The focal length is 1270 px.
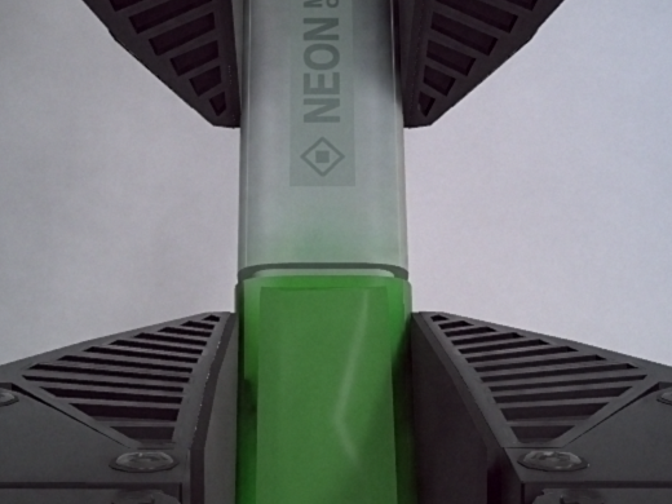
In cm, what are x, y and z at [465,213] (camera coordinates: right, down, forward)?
(3.7, -1.1, 36.2)

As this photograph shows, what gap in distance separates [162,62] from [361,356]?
4.9cm

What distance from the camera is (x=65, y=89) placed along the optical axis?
0.374 m

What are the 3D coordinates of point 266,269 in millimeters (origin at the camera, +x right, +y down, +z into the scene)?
(-9, 2, 172)

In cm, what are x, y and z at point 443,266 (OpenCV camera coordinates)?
(3.0, 0.4, 35.6)

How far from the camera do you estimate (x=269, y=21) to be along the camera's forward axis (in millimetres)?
183

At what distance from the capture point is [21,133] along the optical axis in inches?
14.50

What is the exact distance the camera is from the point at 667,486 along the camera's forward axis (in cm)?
9.6

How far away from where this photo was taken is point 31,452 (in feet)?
0.336

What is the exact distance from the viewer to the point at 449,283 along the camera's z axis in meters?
0.354

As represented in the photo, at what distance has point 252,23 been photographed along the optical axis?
0.184m

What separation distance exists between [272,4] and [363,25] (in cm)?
1.4

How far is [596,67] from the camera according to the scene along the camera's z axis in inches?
14.98

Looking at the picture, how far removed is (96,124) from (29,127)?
0.020 m

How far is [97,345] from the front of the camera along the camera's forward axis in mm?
145

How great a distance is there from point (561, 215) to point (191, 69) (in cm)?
20.7

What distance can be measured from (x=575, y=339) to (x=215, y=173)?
0.367 feet
